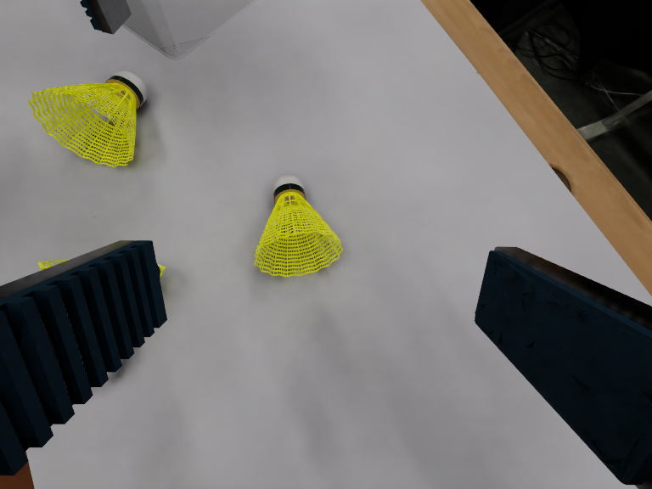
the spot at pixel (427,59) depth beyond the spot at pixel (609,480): 10cm
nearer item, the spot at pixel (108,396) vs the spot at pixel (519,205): the spot at pixel (108,396)
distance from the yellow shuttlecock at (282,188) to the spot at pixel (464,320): 19cm
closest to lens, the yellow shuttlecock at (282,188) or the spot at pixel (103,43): the yellow shuttlecock at (282,188)
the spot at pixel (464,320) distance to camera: 23cm
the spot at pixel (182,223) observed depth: 22cm
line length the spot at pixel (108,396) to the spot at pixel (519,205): 38cm
